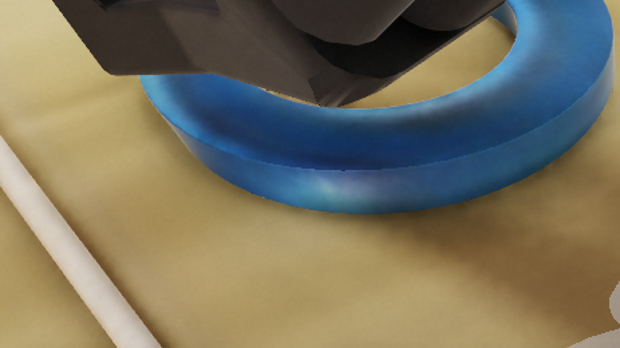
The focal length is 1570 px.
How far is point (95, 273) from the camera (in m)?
0.20
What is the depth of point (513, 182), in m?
0.21
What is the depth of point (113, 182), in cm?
21.9
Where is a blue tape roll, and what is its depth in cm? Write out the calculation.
Position in the image: (469, 161)
Endpoints: (203, 164), (614, 54)
Size in the image = sqrt((614 - 203)^2 + (164 - 54)^2) = 425 px
Real size ≈ 6.0 cm
Distance from the camera = focal length * real size / size in the image = 1570 * 6.0 / 425 = 22.2 cm
